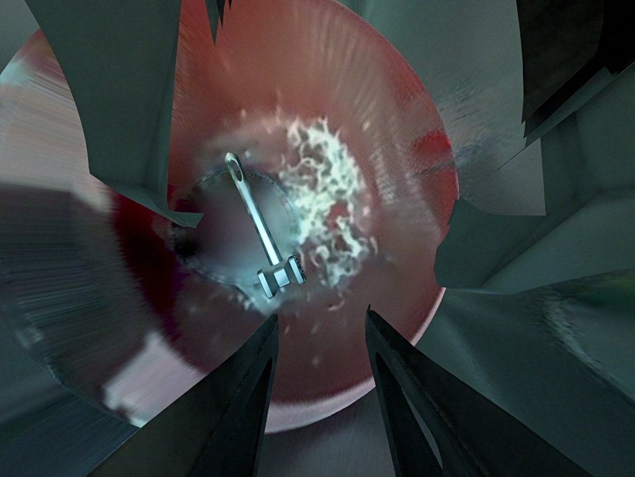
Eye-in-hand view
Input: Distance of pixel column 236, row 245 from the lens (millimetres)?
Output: It's about 317 millimetres away.
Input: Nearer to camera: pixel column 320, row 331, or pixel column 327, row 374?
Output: Pixel column 327, row 374 is nearer the lens.
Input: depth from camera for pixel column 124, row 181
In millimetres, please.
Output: Approximately 13 millimetres.
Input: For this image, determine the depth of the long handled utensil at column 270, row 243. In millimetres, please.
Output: Depth: 297 millimetres.
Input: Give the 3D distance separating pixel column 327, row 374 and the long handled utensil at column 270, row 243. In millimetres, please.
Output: I'd say 188 millimetres.
